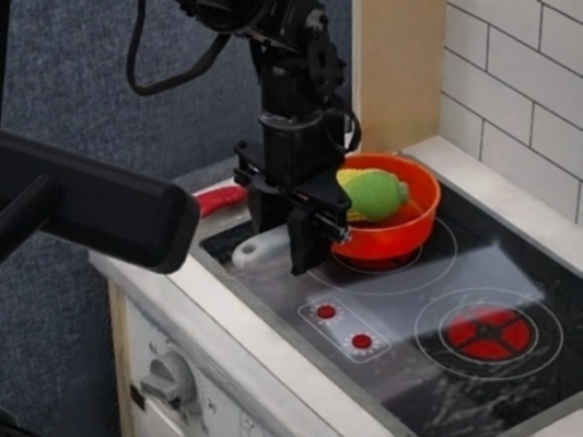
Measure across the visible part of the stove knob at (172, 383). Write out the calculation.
Actual size ≈ 2.8 cm
Edge pixels: (160, 399), (186, 367)
Apparent size = √((186 − 160)² + (399 − 367)²) = 41 px
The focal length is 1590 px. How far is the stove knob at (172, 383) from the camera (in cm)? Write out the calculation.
Depth = focal length × actual size / apparent size = 1590 × 2.8 / 41 = 108.6 cm
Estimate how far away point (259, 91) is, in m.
1.331
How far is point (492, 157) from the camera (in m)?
1.150
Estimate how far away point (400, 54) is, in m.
1.132
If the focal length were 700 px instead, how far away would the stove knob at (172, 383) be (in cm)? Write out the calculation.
Depth = focal length × actual size / apparent size = 700 × 2.8 / 41 = 47.8 cm
